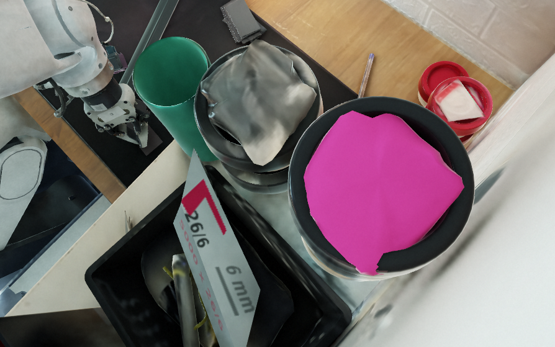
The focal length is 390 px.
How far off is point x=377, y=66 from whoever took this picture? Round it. Approximately 0.71 metres.
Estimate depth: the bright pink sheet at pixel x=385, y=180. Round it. I'd say 0.15 metres.
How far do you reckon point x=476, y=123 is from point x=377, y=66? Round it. Looks like 0.26 metres.
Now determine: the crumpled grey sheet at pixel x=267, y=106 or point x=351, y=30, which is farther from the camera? Point x=351, y=30 sits farther back.
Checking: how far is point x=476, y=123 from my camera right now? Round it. Maybe 0.49 metres.
